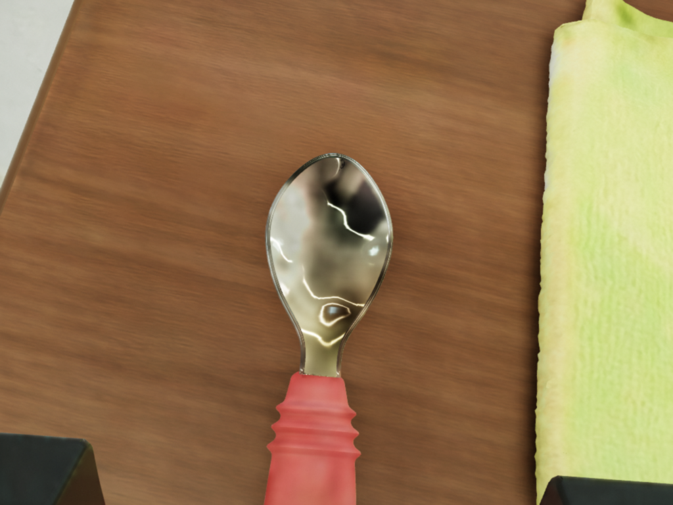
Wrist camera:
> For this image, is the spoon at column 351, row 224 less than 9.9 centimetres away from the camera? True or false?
false
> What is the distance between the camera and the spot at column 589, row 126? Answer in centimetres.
around 21.5 centimetres
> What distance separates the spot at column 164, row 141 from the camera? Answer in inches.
around 9.0 inches
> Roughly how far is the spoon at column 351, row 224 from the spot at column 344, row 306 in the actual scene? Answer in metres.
around 0.021 metres
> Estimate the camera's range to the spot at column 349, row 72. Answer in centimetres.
around 23.8 centimetres
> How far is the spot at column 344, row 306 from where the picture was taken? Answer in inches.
around 6.7 inches
